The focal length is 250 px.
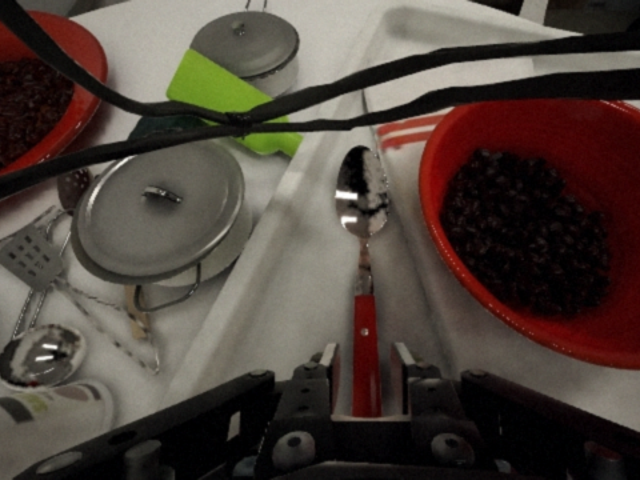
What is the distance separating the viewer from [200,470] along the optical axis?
0.07 metres

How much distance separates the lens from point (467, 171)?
160mm

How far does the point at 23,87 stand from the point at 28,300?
0.22 metres

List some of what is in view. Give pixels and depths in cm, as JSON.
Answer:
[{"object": "lidded steel pot", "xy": [208, 266], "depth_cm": 17.4}, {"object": "red-handled spoon", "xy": [358, 183], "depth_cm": 18.7}]

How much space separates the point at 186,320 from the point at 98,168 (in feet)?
0.53

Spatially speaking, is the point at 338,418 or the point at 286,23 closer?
the point at 338,418

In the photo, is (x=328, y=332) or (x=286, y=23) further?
(x=286, y=23)

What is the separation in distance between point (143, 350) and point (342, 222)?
152 millimetres

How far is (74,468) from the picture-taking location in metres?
0.06

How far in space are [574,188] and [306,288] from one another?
0.21 m

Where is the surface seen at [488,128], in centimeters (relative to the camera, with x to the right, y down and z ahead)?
(11.7, -7.6, 15.3)

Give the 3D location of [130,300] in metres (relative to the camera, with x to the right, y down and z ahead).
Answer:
(-0.121, 0.040, 0.193)

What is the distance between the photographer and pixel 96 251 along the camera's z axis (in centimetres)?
16.7

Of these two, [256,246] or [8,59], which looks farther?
[8,59]

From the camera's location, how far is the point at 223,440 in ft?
0.26

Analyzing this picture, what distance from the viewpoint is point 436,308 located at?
0.495 feet

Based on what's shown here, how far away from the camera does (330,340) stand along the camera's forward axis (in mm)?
159

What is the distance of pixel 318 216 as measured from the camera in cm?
19.3
